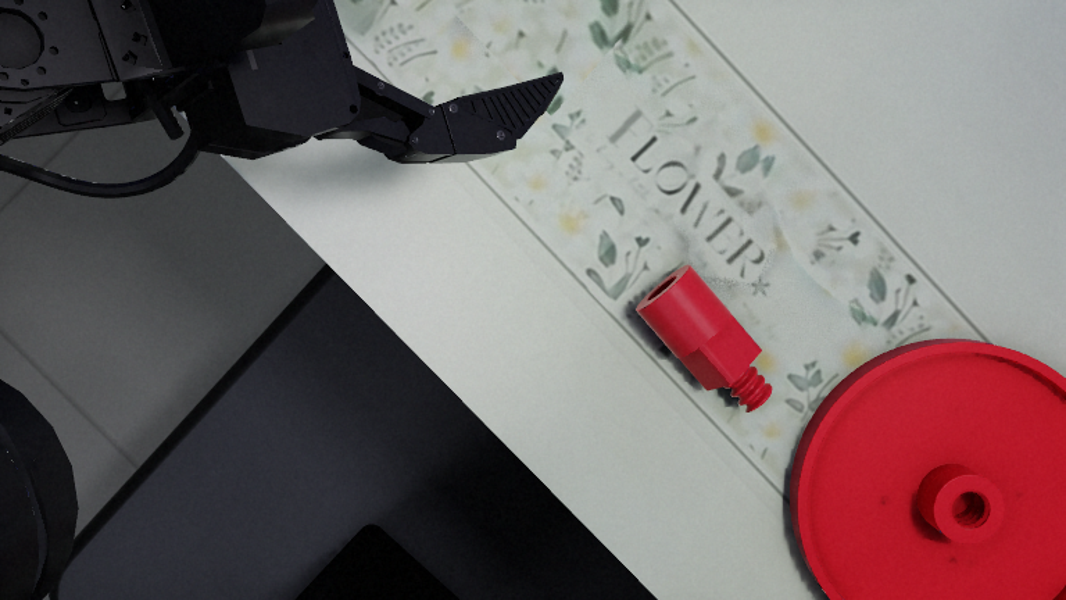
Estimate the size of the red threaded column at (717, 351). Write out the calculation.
Real size ≈ 9.5 cm
Edges: (659, 283), (762, 403)
Apparent size = √((762 - 659)² + (403 - 283)²) = 158 px
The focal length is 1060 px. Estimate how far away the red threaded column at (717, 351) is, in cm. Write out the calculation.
Distance = focal length × real size / apparent size = 1060 × 9.5 / 158 = 63.7 cm
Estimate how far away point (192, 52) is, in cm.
36.9
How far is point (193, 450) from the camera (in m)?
1.103
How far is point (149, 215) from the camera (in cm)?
140.1
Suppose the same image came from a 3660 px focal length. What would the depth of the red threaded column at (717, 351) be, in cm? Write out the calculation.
Distance = focal length × real size / apparent size = 3660 × 9.5 / 158 = 220.1 cm
